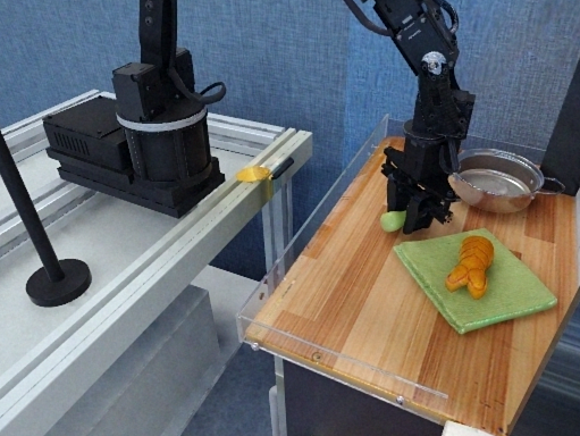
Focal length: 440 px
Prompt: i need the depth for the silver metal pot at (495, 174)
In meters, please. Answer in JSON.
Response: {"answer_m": 0.545}

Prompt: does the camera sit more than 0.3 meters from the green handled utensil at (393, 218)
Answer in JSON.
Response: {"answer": true}

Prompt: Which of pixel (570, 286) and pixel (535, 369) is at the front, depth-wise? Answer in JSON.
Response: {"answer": "pixel (535, 369)"}

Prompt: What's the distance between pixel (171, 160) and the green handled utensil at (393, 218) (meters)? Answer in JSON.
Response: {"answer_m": 0.241}

